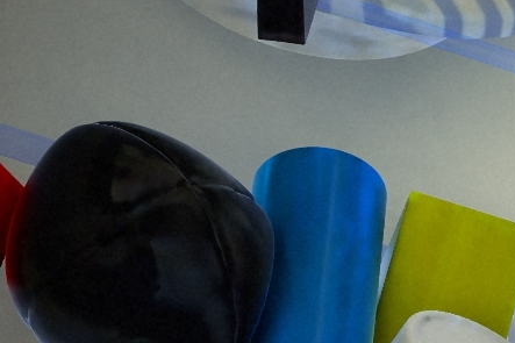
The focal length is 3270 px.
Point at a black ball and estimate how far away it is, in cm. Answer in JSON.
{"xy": [111, 211], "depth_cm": 65.9}
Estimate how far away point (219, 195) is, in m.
0.670
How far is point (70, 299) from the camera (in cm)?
65.7
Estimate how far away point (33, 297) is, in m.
0.663
